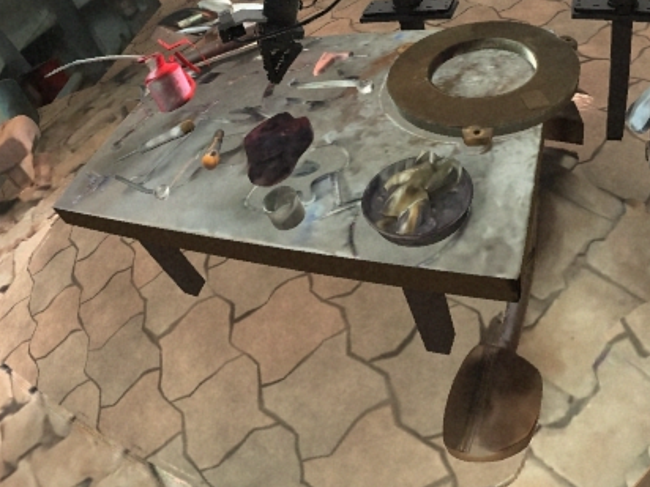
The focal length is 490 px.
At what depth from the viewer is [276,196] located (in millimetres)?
686

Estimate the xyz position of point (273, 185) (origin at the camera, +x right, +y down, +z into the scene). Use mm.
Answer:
(-78, -87, 742)

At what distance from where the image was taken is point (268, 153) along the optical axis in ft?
2.447

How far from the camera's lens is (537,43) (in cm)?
73.3

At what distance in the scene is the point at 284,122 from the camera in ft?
2.604

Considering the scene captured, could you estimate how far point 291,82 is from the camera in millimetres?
903

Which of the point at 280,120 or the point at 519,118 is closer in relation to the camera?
the point at 519,118

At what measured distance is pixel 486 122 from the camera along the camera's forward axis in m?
0.648

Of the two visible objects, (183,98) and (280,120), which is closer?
(280,120)

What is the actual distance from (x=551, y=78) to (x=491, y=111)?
0.122 m

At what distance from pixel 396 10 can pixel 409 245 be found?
0.631 meters

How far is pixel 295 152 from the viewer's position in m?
0.746

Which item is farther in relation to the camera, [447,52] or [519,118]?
[447,52]

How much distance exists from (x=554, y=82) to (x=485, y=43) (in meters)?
0.189

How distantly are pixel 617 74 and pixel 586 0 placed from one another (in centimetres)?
17.9

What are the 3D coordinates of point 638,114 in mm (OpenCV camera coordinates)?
(221, -89, 292)

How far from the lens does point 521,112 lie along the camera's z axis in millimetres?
638
